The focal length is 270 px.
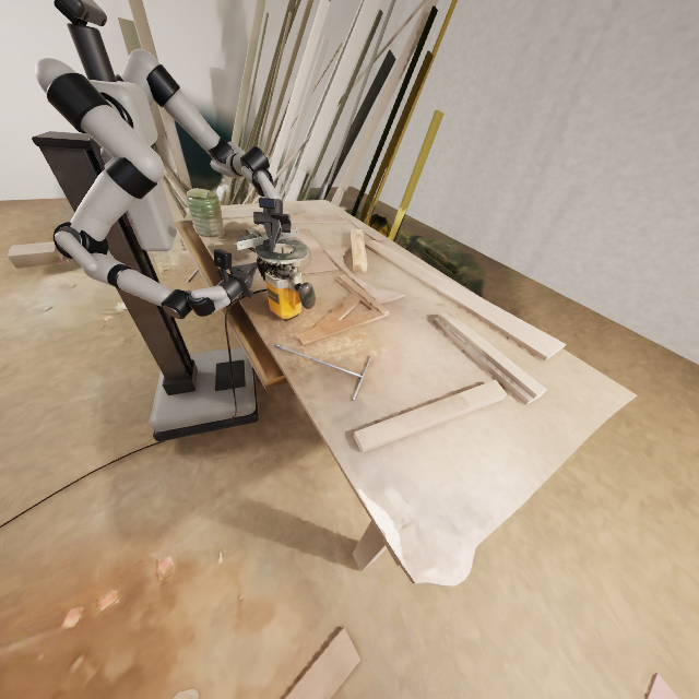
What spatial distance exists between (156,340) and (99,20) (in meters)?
0.935

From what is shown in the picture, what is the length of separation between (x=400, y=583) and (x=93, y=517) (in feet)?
4.260

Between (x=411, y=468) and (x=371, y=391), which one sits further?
(x=371, y=391)

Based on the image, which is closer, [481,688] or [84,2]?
[84,2]

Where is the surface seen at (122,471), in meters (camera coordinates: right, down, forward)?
(-1.064, 0.572, 1.282)

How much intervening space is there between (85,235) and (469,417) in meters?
1.107

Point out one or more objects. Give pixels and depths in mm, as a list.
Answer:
- green ribbed container [200, 211]: 1313 mm
- brown curved wooden offcut [323, 262]: 1336 mm
- grooved wooden beam [508, 377]: 875 mm
- long wooden plank [499, 318]: 1128 mm

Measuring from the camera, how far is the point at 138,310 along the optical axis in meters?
1.059

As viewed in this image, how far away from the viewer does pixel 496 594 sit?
1.101 meters

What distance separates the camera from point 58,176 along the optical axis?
745 mm

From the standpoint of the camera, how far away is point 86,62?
647mm

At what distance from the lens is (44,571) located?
1008mm

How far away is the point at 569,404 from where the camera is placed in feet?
2.795

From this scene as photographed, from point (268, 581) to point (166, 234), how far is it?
4.316 ft

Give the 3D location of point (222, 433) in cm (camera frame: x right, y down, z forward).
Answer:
(-68.5, 45.0, 147.0)

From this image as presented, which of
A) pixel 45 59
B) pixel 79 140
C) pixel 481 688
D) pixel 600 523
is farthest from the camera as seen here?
pixel 600 523

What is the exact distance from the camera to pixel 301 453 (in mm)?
1435

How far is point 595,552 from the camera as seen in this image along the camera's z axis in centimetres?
124.9
